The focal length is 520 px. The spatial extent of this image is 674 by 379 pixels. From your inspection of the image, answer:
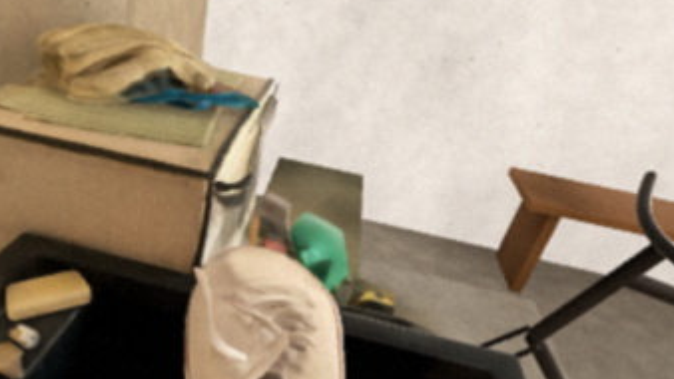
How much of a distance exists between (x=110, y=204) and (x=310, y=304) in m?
0.395

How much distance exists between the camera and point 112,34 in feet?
2.073

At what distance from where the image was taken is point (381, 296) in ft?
5.015

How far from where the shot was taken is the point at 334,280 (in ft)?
4.493

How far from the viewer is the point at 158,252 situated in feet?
1.940

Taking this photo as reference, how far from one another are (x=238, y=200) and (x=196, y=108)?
0.150 meters

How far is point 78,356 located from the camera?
1.832ft

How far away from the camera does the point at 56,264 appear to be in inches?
22.05

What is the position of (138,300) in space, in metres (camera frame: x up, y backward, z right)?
(-0.132, -0.571, -0.238)

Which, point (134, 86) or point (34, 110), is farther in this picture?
point (134, 86)

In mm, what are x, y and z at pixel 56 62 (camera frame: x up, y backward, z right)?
(164, -631, -366)

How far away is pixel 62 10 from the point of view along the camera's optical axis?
1095mm

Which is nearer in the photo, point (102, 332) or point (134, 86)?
point (102, 332)

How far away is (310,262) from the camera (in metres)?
1.385

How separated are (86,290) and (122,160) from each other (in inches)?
6.03

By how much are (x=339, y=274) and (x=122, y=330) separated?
832mm
